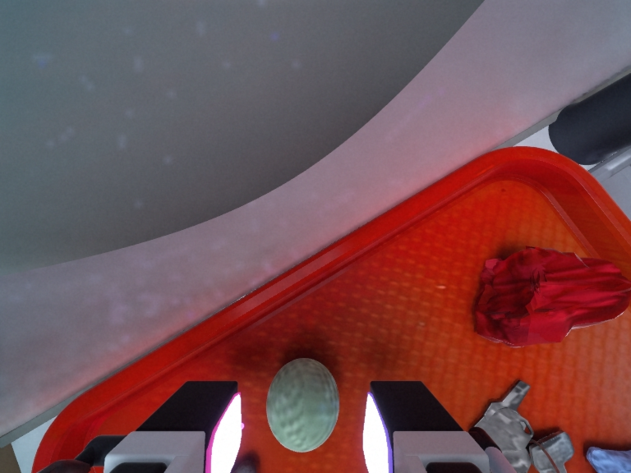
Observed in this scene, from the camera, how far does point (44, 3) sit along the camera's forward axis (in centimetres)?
8.2

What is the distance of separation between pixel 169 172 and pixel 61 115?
0.259 feet

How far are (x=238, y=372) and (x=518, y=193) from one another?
242 millimetres

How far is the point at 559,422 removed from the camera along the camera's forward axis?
0.442ft

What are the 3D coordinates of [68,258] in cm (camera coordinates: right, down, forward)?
(-27.6, 2.4, 22.8)

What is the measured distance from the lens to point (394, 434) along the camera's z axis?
0.227 ft

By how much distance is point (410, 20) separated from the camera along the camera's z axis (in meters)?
0.185

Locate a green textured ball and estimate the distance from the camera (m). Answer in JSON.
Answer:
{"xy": [302, 400], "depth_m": 0.101}

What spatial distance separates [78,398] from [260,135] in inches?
9.41

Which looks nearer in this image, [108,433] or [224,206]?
[108,433]

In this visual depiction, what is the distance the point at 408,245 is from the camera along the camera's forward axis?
0.150 metres

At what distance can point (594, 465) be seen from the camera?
126 mm

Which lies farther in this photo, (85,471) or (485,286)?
(485,286)

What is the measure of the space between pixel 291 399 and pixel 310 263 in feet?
0.234

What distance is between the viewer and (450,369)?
13.9 centimetres

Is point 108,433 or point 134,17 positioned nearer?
point 134,17

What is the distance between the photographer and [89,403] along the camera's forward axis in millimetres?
121

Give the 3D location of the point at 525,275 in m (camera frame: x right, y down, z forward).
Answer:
(0.127, 0.024, 0.123)
